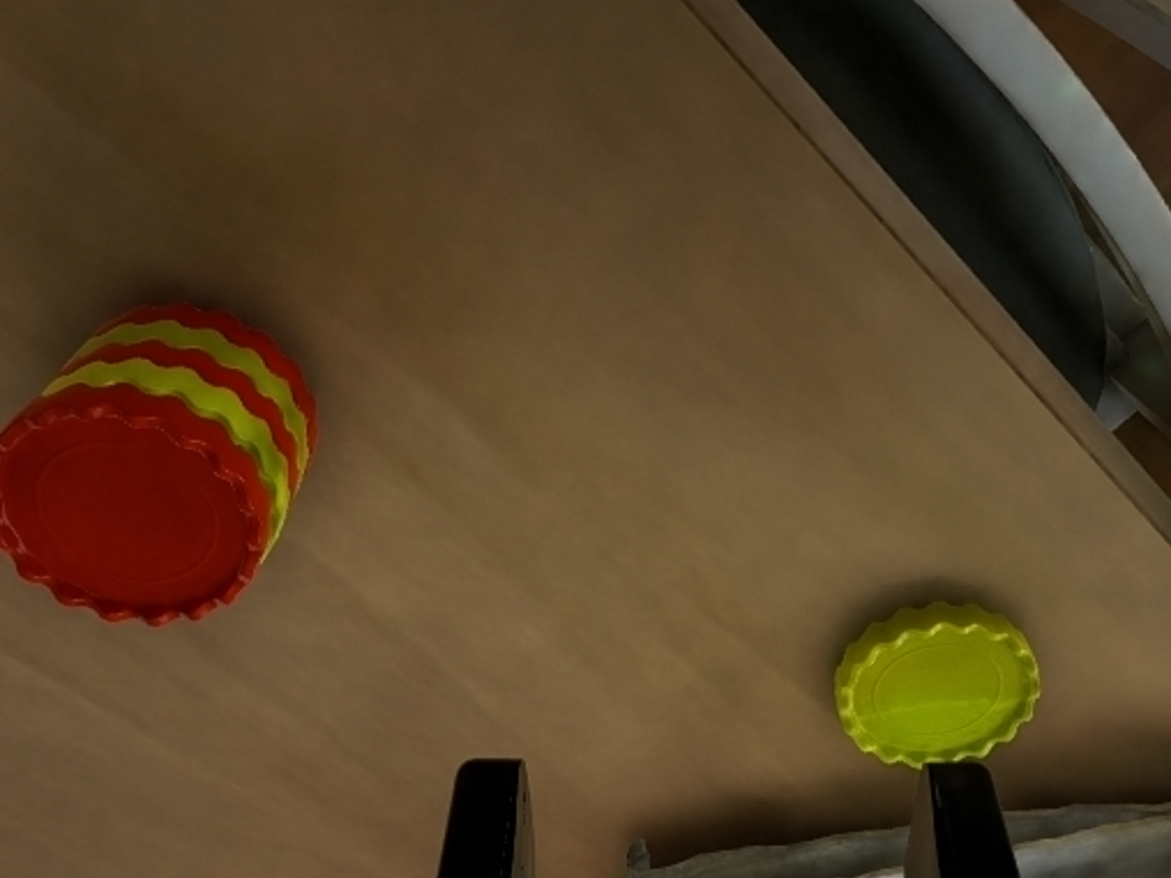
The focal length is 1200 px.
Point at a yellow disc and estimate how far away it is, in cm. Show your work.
Pixel: (907, 710)
Opposite edges: (837, 698), (1037, 667)
Apparent span = sqrt((1037 - 837)**2 + (698 - 667)**2) = 202 px
Physical span ~ 3.2 cm
Distance = focal length * physical span / apparent span = 1200 * 3.2 / 202 = 19.0 cm
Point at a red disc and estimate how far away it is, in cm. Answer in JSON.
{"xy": [197, 528], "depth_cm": 14.4}
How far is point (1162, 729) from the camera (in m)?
0.21
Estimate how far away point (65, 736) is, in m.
0.20
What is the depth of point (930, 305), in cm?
15.9
